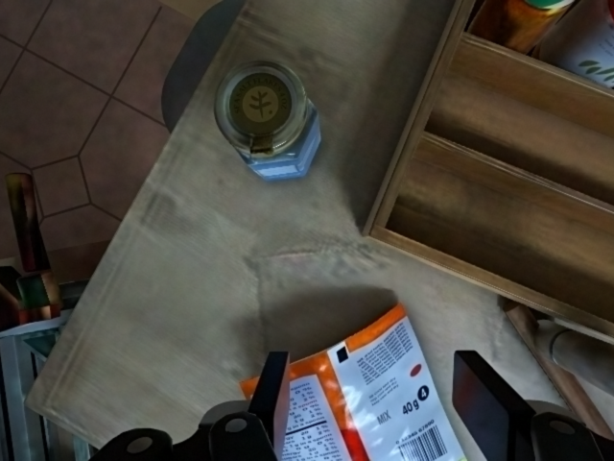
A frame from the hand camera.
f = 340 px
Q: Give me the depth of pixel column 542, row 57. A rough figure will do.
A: ~22 cm
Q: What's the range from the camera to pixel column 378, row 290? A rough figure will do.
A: ~25 cm
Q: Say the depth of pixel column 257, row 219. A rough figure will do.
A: ~26 cm
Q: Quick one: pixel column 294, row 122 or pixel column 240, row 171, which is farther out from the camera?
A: pixel column 240, row 171
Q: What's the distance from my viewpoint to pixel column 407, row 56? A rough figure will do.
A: ~25 cm
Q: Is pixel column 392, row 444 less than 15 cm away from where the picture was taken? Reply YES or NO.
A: NO
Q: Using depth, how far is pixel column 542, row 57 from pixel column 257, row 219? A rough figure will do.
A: ~22 cm
